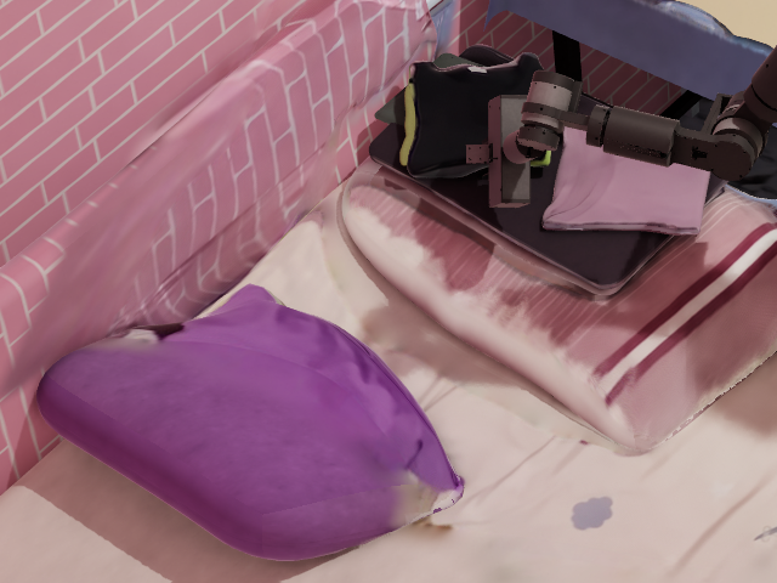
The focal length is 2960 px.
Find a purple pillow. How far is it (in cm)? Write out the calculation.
Location: (214, 439)
Endpoints: (123, 331), (413, 521)
Span in pixels = √((413 − 123)² + (521 − 331)²) = 347 px
True span ≈ 50.7 cm
Distance from the camera = focal length × true span / span in pixels = 2960 × 50.7 / 347 = 432.5 cm
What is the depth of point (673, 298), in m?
4.263
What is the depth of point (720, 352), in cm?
427.2
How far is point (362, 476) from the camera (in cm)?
416.3
